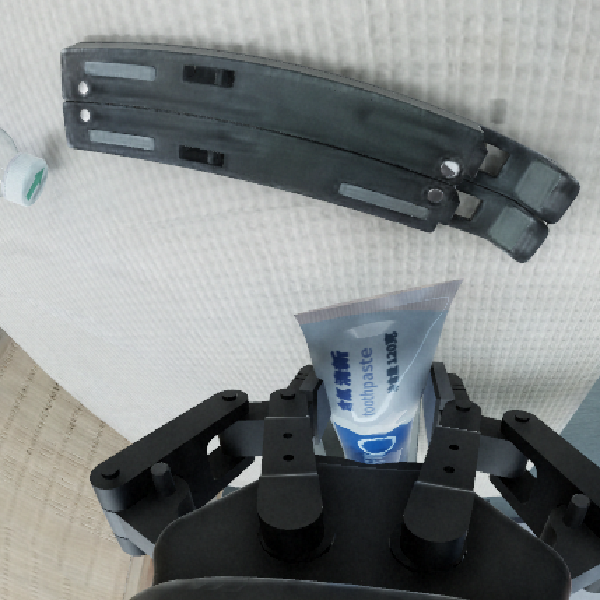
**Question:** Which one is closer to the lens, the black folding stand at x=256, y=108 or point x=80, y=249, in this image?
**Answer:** the black folding stand at x=256, y=108

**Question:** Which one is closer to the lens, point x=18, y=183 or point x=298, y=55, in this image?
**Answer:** point x=298, y=55

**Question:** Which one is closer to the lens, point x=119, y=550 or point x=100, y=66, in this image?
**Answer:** point x=100, y=66

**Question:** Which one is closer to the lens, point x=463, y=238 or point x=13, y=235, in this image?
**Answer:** point x=463, y=238

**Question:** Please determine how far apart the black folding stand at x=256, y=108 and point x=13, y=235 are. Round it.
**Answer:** 0.28 m

